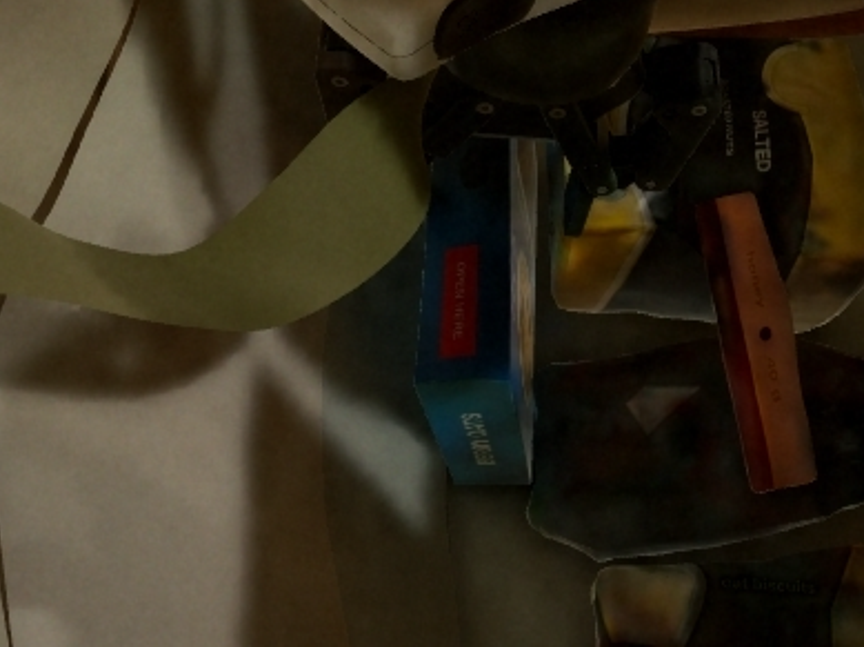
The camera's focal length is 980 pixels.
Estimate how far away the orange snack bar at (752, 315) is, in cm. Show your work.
Actual span ≈ 13.1 cm
Opposite edges: (729, 195), (786, 486)
Apparent span = √((786 − 729)² + (486 − 195)²) = 297 px
Distance = focal length × actual span / apparent span = 980 × 13.1 / 297 = 43.2 cm
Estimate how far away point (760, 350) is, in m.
0.430
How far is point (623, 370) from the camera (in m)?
0.485
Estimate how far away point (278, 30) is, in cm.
36.3
